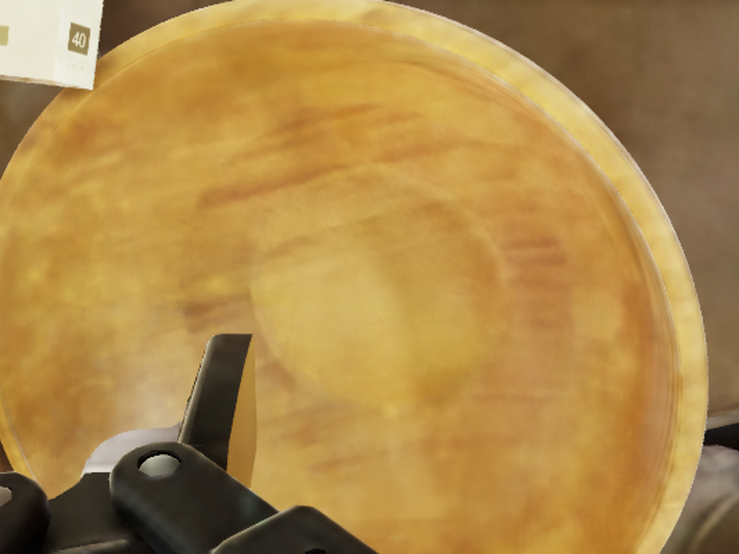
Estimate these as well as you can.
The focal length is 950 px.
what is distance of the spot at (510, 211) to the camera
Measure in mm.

Depth: 410mm.

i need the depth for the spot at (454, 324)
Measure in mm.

It's 446mm away.

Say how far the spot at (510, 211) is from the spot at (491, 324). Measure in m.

Somewhere around 0.059m.

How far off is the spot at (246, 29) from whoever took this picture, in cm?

About 33.7cm from the camera.

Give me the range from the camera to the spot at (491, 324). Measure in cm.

Roughly 44.1cm.

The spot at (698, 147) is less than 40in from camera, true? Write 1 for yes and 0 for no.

1

